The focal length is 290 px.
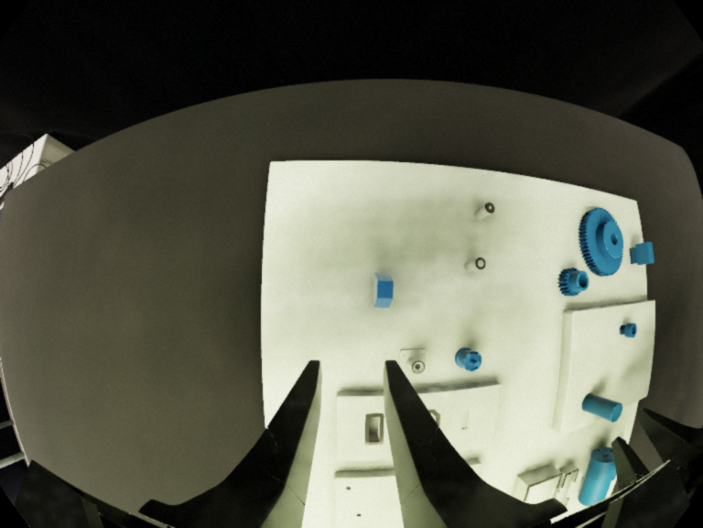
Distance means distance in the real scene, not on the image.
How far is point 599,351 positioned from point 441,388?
148mm

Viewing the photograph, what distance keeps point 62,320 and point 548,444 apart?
0.476 meters

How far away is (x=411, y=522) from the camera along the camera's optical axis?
0.203 ft

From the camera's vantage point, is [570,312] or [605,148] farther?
[605,148]

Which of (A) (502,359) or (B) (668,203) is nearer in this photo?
(A) (502,359)

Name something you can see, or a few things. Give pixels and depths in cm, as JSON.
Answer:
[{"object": "blue rectangular plug", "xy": [643, 249], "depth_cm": 17.6}, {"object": "blue cylinder", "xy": [613, 409], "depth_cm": 13.0}, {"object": "small blue bar", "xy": [385, 298], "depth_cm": 16.0}]

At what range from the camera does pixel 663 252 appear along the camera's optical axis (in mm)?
205

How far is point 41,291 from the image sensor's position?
7.17 inches

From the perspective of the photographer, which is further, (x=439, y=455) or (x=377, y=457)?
(x=377, y=457)

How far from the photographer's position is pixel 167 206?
19.6 cm

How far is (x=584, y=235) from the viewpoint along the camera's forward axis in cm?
18.8

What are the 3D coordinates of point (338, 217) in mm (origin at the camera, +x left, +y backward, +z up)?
(9, -191, 31)

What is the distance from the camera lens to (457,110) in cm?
21.2

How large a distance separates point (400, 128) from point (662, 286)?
367mm

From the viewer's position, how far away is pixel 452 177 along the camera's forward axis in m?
0.197

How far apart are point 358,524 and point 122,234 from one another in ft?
1.006

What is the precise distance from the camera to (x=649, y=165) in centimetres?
22.0

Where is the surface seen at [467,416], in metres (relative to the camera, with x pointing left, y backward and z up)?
(-0.081, -0.169, -0.107)
